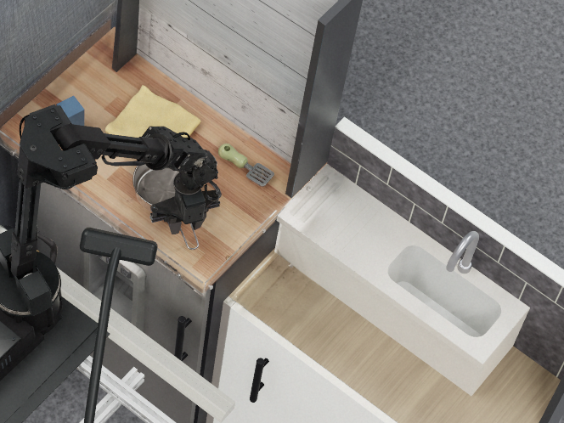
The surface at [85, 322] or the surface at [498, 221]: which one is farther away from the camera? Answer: surface at [498, 221]
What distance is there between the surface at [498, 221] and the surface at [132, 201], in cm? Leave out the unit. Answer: 99
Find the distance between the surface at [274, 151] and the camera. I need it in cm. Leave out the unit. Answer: 260
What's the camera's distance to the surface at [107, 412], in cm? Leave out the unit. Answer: 237
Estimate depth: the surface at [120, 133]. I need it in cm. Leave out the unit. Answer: 258
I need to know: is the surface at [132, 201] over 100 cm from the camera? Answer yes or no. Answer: Yes
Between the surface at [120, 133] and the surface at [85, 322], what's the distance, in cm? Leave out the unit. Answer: 32
